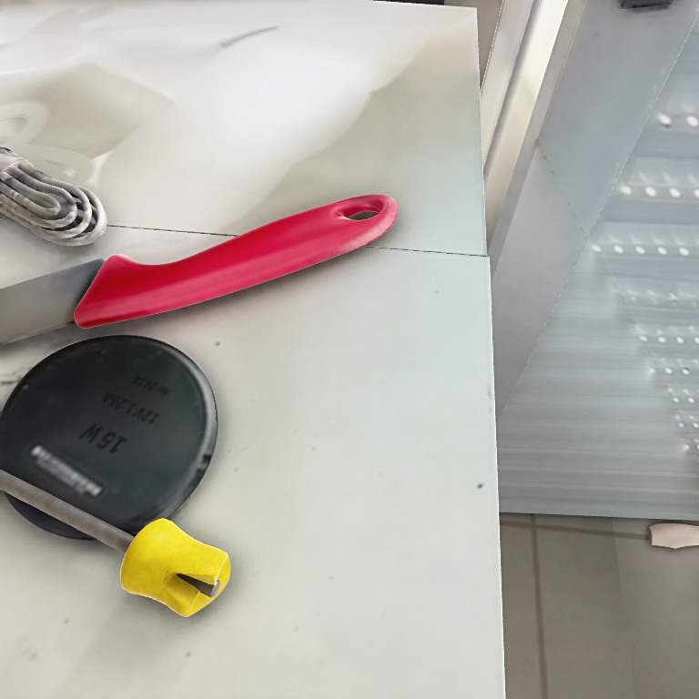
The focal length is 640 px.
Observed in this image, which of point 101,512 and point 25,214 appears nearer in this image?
point 101,512

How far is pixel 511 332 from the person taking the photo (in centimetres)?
70.8

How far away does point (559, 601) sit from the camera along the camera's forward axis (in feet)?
3.703

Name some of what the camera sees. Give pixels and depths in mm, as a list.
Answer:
- bundled grey cord [46, 209]: 289 mm
- yellow handled screwdriver [165, 552]: 207 mm
- red handled kitchen knife [200, 275]: 278 mm

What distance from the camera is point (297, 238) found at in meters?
0.290

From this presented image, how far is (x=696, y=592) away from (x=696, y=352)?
2.022 feet

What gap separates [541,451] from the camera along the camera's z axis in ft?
3.330

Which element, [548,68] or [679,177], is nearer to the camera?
[548,68]

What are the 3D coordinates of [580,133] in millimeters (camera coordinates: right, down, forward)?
(174, -163, 484)

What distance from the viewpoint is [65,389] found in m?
0.257

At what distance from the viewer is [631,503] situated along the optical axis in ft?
3.855

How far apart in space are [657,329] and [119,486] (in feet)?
2.169

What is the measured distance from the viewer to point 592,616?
1116mm

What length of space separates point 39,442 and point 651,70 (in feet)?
1.448

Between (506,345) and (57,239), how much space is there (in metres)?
0.537

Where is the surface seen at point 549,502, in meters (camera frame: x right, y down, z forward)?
(0.367, 0.282, 1.176)

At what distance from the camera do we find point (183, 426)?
0.249 metres
